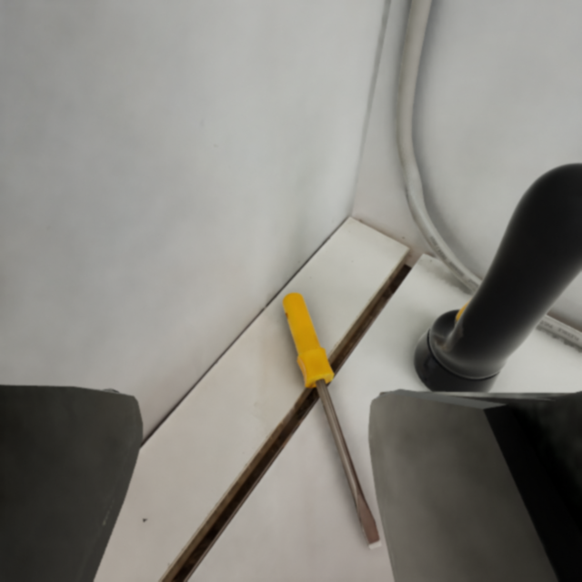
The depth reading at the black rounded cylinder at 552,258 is 167 mm.
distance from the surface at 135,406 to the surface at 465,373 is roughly 187 mm
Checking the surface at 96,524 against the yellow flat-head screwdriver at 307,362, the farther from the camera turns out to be the yellow flat-head screwdriver at 307,362.
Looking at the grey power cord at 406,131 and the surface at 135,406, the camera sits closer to the surface at 135,406.
